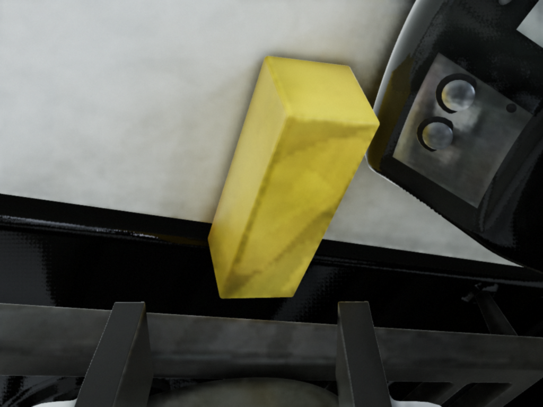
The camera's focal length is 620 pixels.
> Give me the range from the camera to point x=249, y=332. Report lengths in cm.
It's roughly 21.2 centimeters from the lens.
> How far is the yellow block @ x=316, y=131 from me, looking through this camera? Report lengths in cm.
Its depth is about 15.8 centimeters.
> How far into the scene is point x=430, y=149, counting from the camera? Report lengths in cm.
Approximately 16.9 centimeters.
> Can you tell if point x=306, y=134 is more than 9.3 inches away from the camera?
No
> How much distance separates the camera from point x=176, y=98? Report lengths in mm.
Roughly 174 millimeters from the viewpoint.
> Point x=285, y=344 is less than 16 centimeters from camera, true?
No
